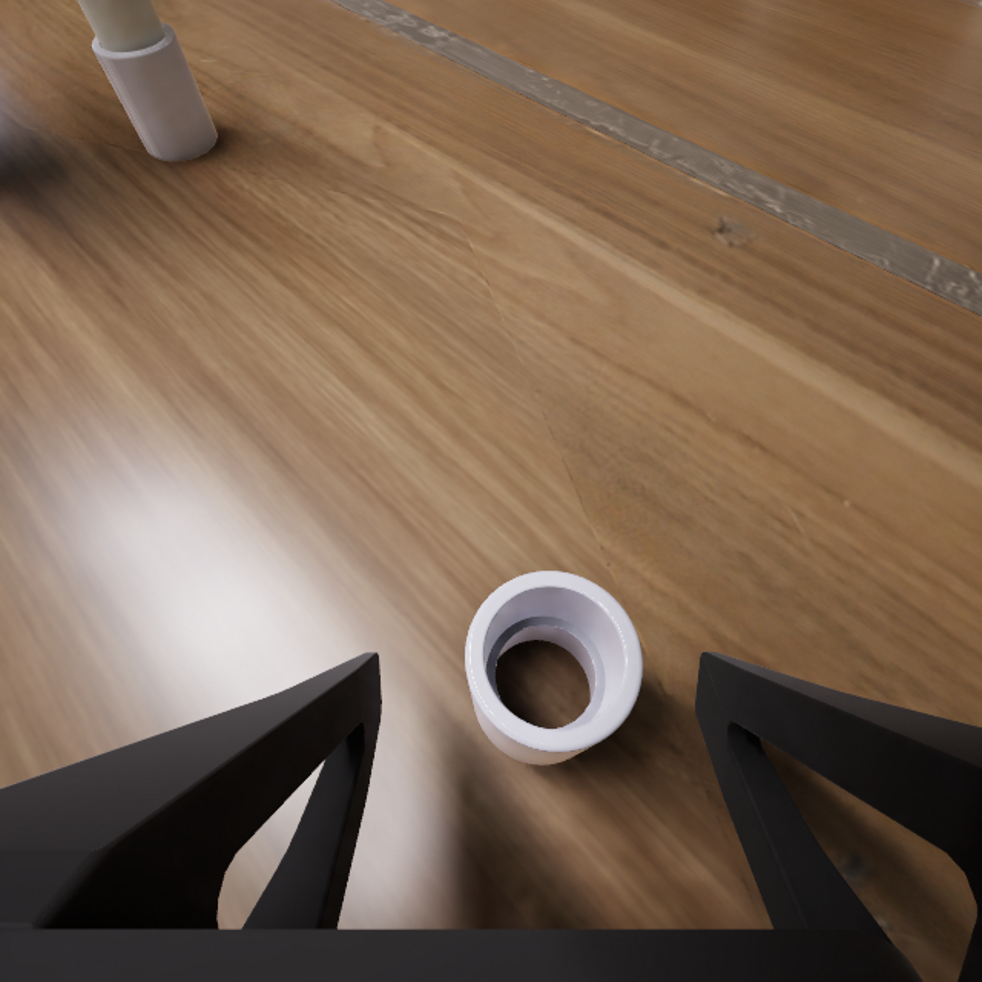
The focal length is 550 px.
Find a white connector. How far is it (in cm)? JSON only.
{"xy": [556, 594], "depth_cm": 11.2}
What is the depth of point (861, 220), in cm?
23.1
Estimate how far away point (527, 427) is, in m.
0.179
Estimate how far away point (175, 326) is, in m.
0.203
